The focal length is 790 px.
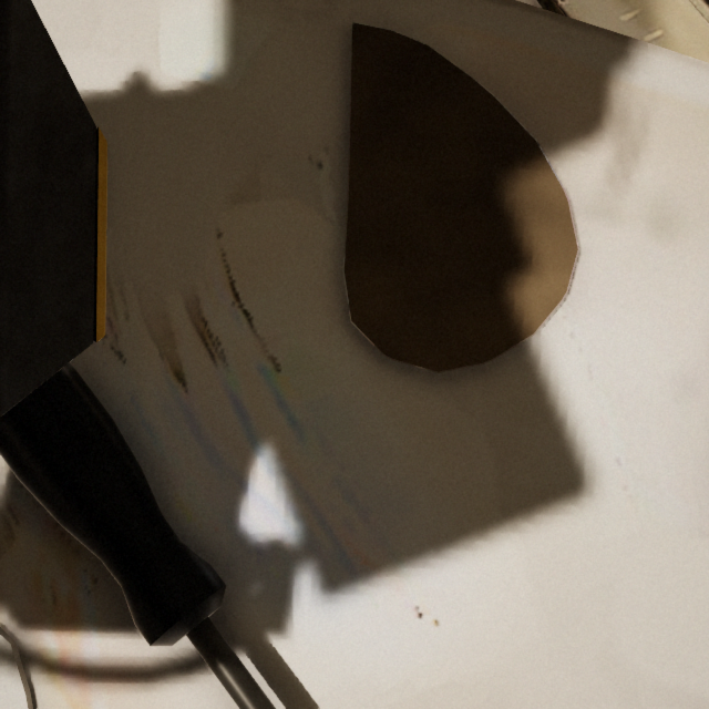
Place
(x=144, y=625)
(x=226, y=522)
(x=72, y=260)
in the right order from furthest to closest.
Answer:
(x=226, y=522)
(x=144, y=625)
(x=72, y=260)

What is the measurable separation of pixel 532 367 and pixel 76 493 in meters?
0.111

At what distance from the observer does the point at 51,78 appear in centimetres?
11.4

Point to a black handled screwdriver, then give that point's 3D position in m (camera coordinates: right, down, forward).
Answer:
[100,493], at (-0.058, 0.032, 0.181)

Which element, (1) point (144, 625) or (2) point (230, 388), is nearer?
(1) point (144, 625)

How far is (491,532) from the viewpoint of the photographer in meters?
0.190

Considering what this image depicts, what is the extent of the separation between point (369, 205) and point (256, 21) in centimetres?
6.1

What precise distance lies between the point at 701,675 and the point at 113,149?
0.645 feet

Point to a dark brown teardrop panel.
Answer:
[424,222]

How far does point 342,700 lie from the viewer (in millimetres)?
190

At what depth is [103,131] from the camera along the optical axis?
215 mm

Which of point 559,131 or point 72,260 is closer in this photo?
point 72,260

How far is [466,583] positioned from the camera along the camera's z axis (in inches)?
7.46

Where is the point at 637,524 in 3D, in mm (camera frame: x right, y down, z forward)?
(67, 40, 187)

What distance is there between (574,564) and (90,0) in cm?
19.7

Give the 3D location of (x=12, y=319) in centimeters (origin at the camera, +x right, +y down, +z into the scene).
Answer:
(-4.4, -0.4, 10.1)

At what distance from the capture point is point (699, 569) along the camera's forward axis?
0.603ft

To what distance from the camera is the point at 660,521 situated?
0.186 metres

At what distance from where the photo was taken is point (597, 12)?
44.5 cm
